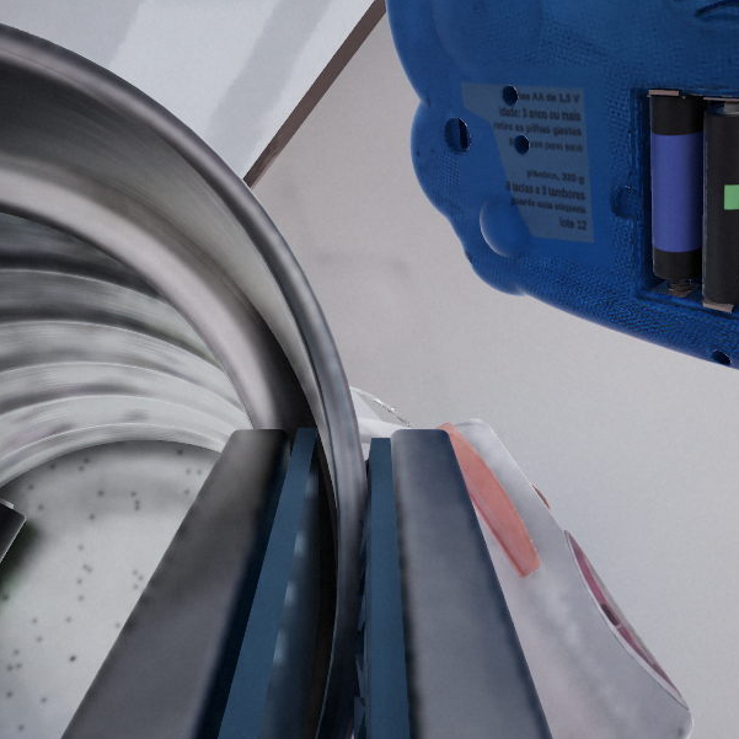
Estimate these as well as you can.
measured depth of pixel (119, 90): 9.4 centimetres
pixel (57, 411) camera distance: 22.0 centimetres
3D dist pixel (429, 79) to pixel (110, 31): 26.5 centimetres
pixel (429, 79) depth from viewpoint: 26.8 centimetres
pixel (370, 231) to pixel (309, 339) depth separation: 155.1 centimetres
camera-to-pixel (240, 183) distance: 8.9 centimetres
